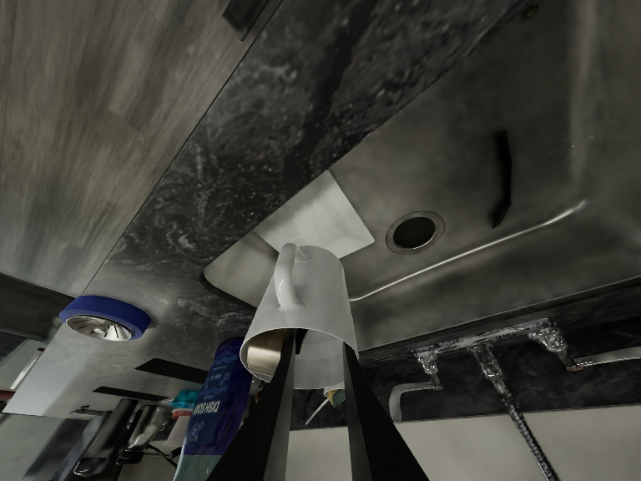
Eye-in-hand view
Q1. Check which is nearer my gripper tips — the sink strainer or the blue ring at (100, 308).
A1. the blue ring

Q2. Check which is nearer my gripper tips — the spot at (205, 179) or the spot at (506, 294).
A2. the spot at (205, 179)

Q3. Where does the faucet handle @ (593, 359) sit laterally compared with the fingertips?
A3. right: 15.5 inches

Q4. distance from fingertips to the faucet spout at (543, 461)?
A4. 16.0 inches

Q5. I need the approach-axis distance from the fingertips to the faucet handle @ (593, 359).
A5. 4.5 inches

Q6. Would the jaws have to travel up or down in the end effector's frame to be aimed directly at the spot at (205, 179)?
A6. up

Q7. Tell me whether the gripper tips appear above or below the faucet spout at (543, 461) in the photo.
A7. above

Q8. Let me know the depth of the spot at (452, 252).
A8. 16.7 inches

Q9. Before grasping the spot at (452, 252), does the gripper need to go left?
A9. no

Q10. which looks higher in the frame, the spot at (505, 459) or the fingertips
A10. the fingertips

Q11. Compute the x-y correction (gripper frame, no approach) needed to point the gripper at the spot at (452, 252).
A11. right: 11.6 inches; down: 2.6 inches

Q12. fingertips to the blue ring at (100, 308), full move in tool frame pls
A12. left: 12.5 inches; down: 3.4 inches; forward: 5.5 inches

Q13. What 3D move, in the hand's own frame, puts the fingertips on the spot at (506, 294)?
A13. right: 13.2 inches; down: 4.1 inches; forward: 7.9 inches

